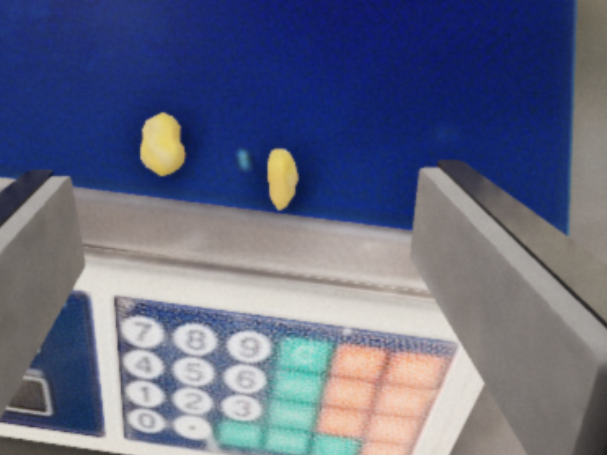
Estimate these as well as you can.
The z-distance from the camera to the yellow dough crumb at (160,157) is 123mm.
The photo places the surface at (188,31) at a depth of 133mm.
The surface at (354,77) appears at a camera distance of 134mm.
The z-distance from the camera to the surface at (229,437) is 194mm.
The distance between the lens and the surface at (602,309) is 51mm.
The vector from the surface at (0,110) to the surface at (354,77) has a length of 92mm.
The distance from the camera to the surface at (392,82) is 135mm.
The distance separating the yellow dough crumb at (160,157) and the surface at (332,113) is roughly 45mm.
